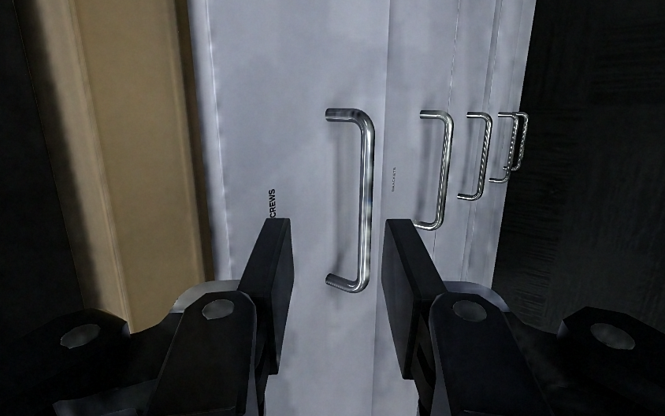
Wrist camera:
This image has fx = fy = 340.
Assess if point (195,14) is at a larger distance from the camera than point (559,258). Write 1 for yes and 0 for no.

0

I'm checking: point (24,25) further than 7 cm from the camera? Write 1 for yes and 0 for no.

1

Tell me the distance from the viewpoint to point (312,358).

21.5 cm.

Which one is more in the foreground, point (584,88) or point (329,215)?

Point (329,215).

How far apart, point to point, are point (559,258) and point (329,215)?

78.5 cm.

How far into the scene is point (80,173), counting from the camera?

11.8 cm.

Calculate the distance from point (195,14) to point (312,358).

19.4 cm.

